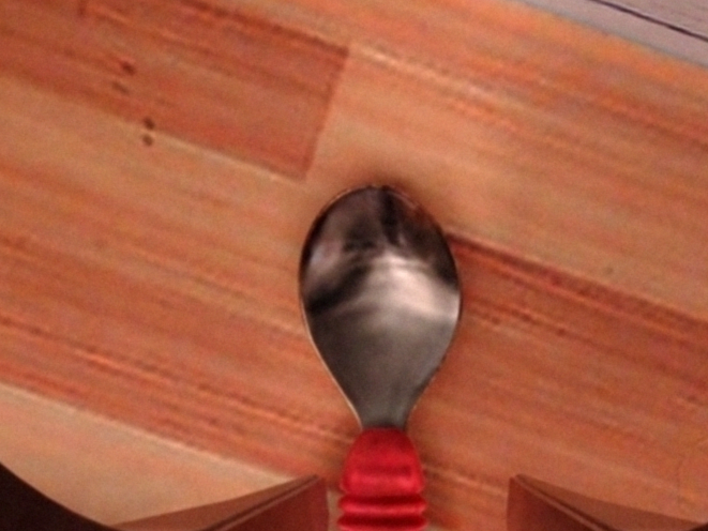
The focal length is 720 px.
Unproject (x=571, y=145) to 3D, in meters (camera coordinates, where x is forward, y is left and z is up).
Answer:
(0.149, -0.046, 0.025)

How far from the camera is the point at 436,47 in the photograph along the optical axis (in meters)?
0.15

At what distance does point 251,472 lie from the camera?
15.7cm

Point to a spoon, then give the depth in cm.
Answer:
(381, 301), 15.1 cm

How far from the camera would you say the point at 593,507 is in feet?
0.26

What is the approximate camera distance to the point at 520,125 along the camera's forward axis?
0.491ft

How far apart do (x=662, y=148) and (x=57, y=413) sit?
140 millimetres

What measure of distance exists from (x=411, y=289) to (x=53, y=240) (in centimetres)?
7.6

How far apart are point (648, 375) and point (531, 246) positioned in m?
0.04

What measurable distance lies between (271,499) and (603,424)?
8.6 centimetres

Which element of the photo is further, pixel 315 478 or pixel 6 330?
pixel 6 330

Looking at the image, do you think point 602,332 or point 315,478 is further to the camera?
point 602,332

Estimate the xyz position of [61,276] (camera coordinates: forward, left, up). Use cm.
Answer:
(15.9, 6.1, -0.2)

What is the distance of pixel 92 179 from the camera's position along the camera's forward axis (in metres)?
0.16

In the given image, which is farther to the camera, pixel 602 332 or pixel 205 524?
pixel 602 332

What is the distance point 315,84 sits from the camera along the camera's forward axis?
15.3 centimetres

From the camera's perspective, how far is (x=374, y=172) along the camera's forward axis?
0.501ft

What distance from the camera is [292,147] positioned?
154mm
